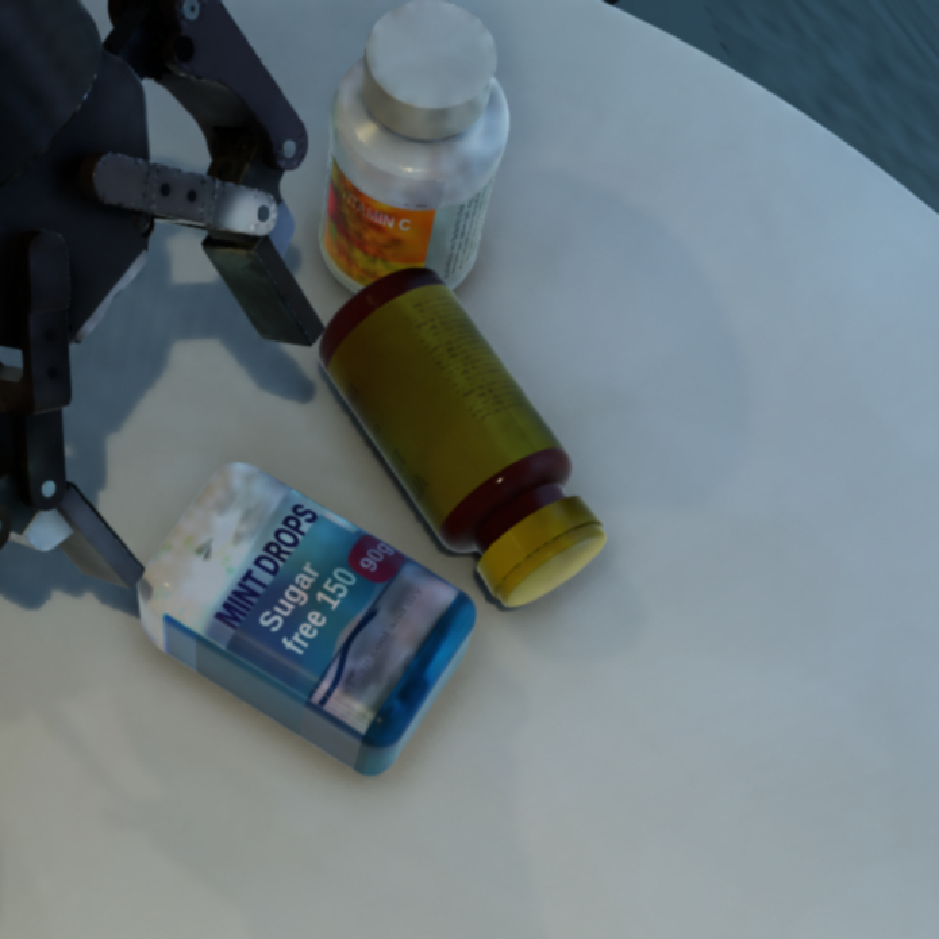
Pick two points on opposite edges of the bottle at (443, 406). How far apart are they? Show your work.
True size ≈ 4.8 cm
Endpoints: (379, 451), (505, 364)
Apparent size = sqrt((505 - 379)^2 + (451 - 364)^2) = 153 px
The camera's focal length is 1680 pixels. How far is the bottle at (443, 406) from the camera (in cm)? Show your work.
Distance = focal length * true size / apparent size = 1680 * 4.8 / 153 = 52.7 cm
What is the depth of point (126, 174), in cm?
40.4
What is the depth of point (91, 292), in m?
0.42
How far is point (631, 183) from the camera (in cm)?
60.5
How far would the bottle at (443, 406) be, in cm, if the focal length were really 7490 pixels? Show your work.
Distance = focal length * true size / apparent size = 7490 * 4.8 / 153 = 235.0 cm
